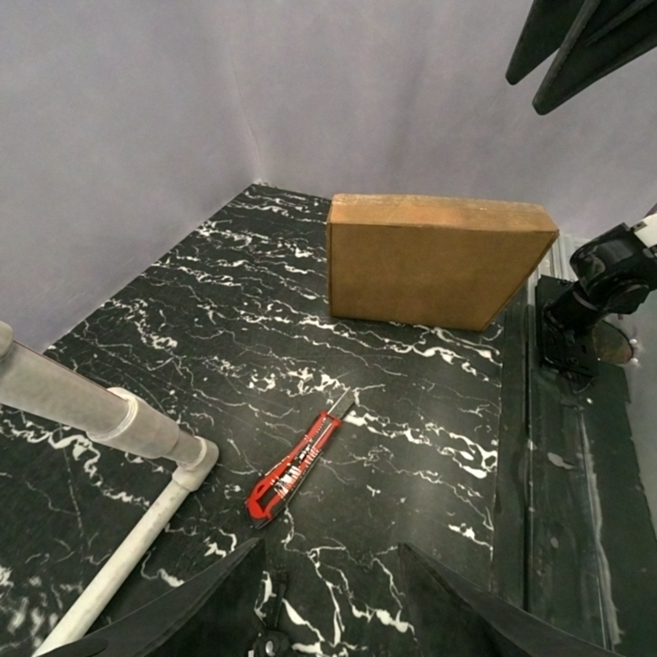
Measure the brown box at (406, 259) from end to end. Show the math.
Actual span ≈ 26.6 cm
Endpoints: (326, 253), (535, 269)
Apparent span = √((535 - 326)² + (269 - 253)²) = 210 px
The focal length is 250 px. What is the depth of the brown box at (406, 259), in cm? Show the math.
Depth = focal length × actual span / apparent span = 250 × 26.6 / 210 = 31.7 cm
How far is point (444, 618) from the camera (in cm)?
6.4
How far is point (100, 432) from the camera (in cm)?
16.6
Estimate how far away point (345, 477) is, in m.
0.305
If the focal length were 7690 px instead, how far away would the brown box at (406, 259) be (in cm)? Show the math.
Depth = focal length × actual span / apparent span = 7690 × 26.6 / 210 = 974.1 cm
